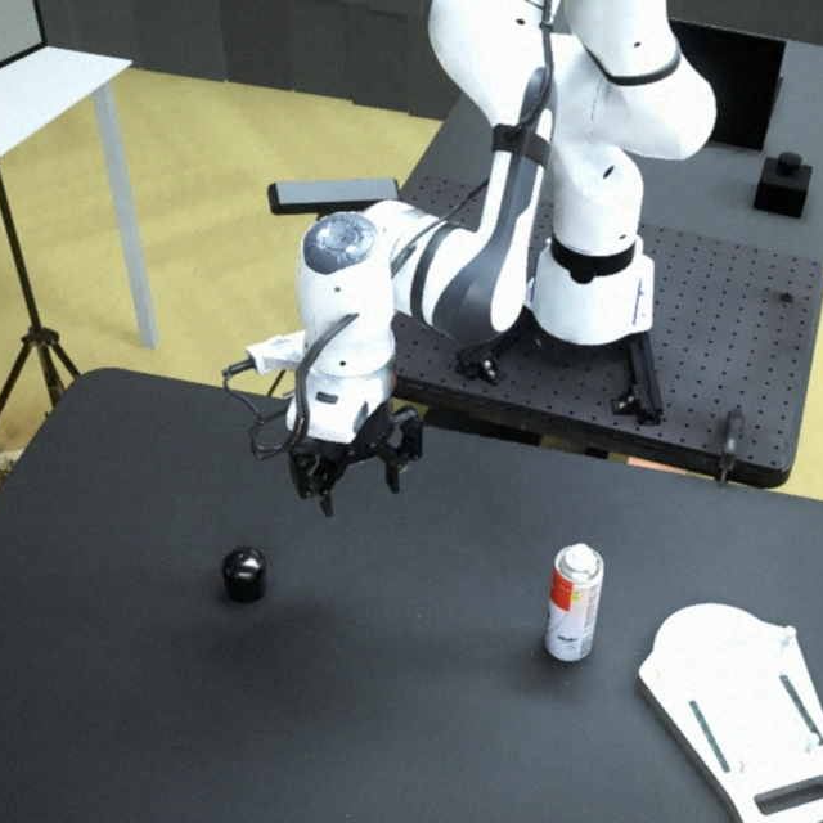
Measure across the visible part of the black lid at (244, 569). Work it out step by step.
Physical size: about 6.6 cm
Endpoints: (241, 546), (249, 603)
Size in pixels = sqrt((249 - 241)^2 + (603 - 546)^2) = 58 px
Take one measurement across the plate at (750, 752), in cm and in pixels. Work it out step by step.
Physical size: about 16.1 cm
Endpoints: (681, 745), (814, 694)
Size in pixels = sqrt((814 - 681)^2 + (745 - 694)^2) = 142 px
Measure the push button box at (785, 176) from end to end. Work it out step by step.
Physical size: about 9.8 cm
Endpoints: (776, 213), (791, 153)
Size in pixels = sqrt((791 - 776)^2 + (213 - 153)^2) = 62 px
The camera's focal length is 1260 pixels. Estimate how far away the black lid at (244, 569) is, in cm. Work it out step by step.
Depth = focal length * physical size / size in pixels = 1260 * 6.6 / 58 = 143.4 cm
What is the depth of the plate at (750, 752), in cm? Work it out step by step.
Depth = focal length * physical size / size in pixels = 1260 * 16.1 / 142 = 142.9 cm
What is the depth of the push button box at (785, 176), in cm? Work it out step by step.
Depth = focal length * physical size / size in pixels = 1260 * 9.8 / 62 = 199.2 cm
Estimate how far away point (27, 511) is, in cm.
153.4
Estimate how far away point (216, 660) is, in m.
1.393
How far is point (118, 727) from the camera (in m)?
1.327
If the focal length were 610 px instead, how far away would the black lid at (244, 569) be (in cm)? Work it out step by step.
Depth = focal length * physical size / size in pixels = 610 * 6.6 / 58 = 69.4 cm
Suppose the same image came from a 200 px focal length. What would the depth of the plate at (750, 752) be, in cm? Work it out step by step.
Depth = focal length * physical size / size in pixels = 200 * 16.1 / 142 = 22.7 cm
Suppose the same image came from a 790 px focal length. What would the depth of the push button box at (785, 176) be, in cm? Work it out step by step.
Depth = focal length * physical size / size in pixels = 790 * 9.8 / 62 = 124.9 cm
